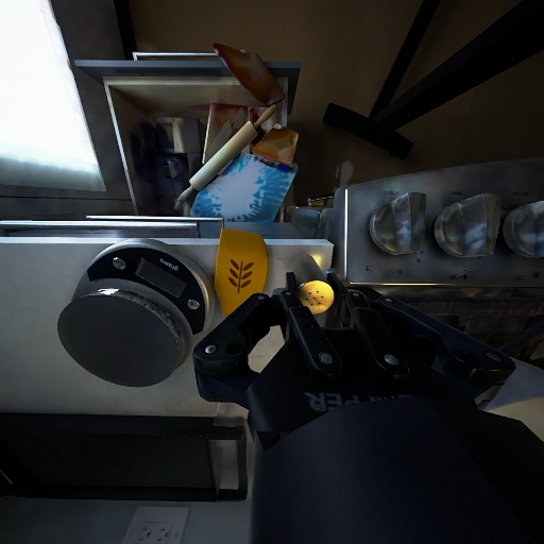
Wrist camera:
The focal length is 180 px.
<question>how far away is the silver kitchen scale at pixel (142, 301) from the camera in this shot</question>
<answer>Approximately 204 millimeters</answer>
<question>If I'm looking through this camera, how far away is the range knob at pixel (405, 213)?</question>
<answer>Approximately 162 millimeters</answer>
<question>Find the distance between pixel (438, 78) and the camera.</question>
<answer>Approximately 447 millimeters</answer>
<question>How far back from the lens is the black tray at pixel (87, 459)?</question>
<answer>Approximately 349 millimeters</answer>
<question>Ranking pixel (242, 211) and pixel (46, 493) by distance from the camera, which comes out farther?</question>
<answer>Pixel (242, 211)</answer>
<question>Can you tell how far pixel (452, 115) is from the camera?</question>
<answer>Approximately 892 millimeters</answer>
